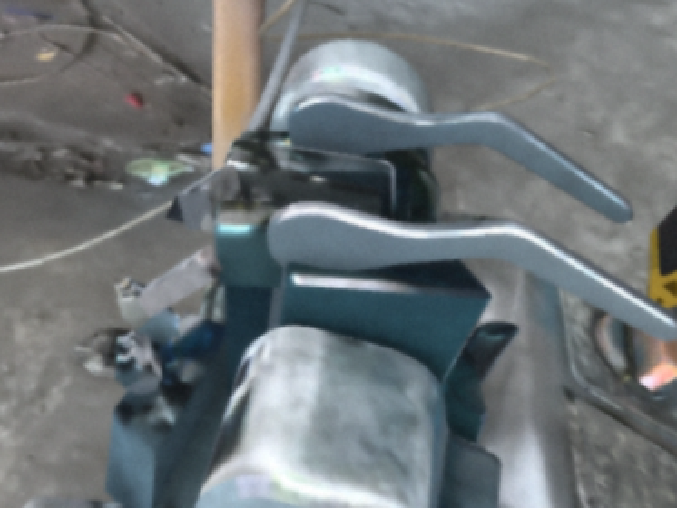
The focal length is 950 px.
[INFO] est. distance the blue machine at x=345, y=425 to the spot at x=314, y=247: 2.4 in
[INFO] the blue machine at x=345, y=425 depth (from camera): 11.6 in
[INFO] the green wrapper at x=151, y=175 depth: 80.3 in
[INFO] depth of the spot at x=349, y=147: 14.7 in
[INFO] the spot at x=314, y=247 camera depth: 12.5 in
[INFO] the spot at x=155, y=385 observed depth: 15.5 in
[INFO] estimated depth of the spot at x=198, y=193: 13.9 in
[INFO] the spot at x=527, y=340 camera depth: 19.2 in
